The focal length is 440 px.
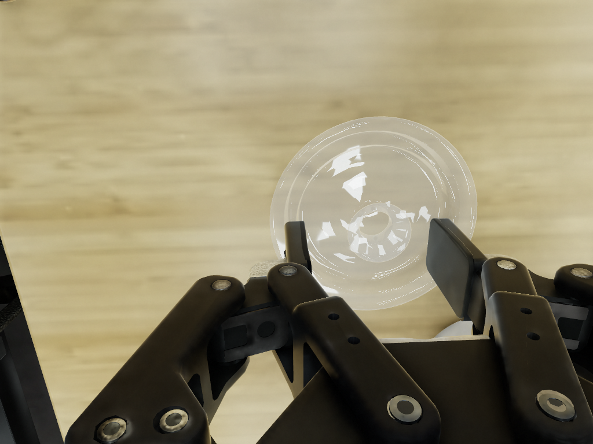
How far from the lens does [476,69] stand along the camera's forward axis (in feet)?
0.60

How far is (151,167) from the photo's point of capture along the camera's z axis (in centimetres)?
19.5

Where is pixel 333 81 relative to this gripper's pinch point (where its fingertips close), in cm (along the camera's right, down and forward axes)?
(-1.2, -6.6, 1.1)

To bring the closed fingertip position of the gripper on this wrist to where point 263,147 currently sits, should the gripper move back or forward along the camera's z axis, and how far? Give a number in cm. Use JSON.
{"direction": "forward", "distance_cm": 2.0}

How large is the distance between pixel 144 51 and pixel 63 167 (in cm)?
6.3

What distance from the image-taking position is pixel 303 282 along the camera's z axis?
117mm

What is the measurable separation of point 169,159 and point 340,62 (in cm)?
8.4

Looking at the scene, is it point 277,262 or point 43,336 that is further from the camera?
point 43,336

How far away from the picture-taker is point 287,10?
17.2 cm

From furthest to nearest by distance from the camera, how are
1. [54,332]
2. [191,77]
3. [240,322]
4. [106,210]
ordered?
[54,332] → [106,210] → [191,77] → [240,322]

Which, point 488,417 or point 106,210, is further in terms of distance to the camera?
point 106,210

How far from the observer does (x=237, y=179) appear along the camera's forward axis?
0.650 ft

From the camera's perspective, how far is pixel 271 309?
0.12 metres

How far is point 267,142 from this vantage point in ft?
0.63

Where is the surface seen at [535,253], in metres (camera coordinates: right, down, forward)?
(0.119, 0.016, 0.218)

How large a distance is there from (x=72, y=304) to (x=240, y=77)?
0.14m

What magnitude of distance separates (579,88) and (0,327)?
14.57 inches

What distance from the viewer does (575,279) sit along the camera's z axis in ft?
0.38

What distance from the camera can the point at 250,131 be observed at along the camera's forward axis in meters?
0.19

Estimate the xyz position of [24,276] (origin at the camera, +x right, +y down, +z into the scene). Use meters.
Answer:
(-0.132, 0.027, 0.213)

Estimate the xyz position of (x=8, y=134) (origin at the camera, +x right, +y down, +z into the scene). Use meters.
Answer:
(-0.122, -0.037, 0.187)

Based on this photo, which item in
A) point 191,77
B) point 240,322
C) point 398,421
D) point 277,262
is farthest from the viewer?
point 191,77

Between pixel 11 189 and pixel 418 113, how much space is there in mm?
183

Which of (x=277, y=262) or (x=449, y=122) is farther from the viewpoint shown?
(x=449, y=122)

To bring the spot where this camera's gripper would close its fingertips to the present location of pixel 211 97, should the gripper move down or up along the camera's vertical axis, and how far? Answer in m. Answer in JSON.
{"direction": "up", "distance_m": 0.059}

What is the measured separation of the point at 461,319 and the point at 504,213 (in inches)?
3.46

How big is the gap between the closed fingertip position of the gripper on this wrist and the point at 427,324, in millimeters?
87
